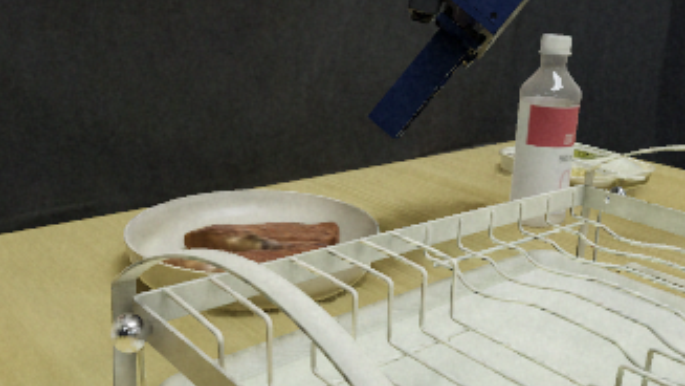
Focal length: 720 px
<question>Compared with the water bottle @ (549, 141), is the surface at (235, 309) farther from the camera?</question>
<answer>no</answer>
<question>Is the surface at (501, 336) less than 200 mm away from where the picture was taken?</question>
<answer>no</answer>
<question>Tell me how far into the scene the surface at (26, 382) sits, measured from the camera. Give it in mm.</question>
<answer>roughly 445 mm</answer>
